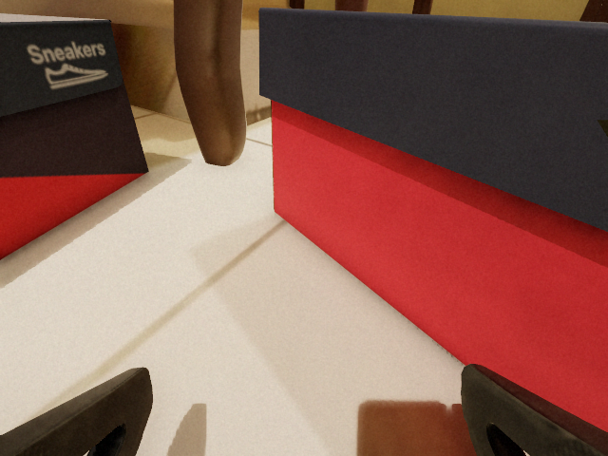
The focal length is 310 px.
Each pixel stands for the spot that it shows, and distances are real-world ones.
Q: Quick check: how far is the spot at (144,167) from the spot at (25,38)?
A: About 0.116 metres.
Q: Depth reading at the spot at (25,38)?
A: About 0.164 metres.
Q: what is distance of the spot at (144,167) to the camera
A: About 0.268 metres.
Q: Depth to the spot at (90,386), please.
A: About 0.122 metres.
